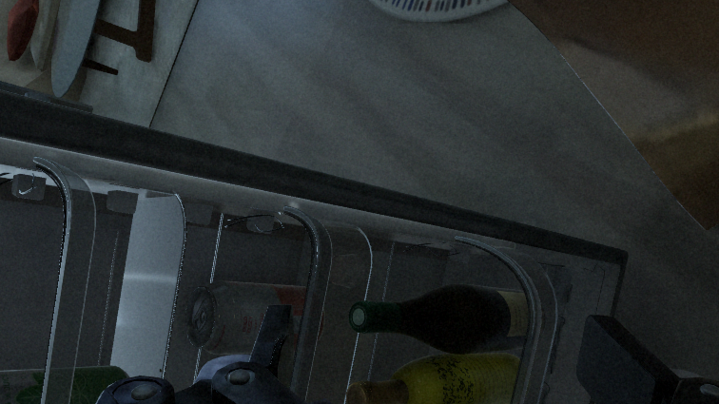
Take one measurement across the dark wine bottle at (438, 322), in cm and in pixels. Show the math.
Physical size ≈ 6.2 cm
Edge pixels: (438, 287), (438, 349)
Apparent size = 349 - 287 = 62 px
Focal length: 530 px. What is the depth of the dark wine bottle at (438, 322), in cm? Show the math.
Distance = focal length · physical size / apparent size = 530 · 6.2 / 62 = 53.0 cm
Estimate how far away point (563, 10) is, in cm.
68.6
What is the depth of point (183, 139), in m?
0.415
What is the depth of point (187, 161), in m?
0.419
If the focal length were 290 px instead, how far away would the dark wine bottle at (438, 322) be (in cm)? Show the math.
Distance = focal length · physical size / apparent size = 290 · 6.2 / 62 = 29.0 cm
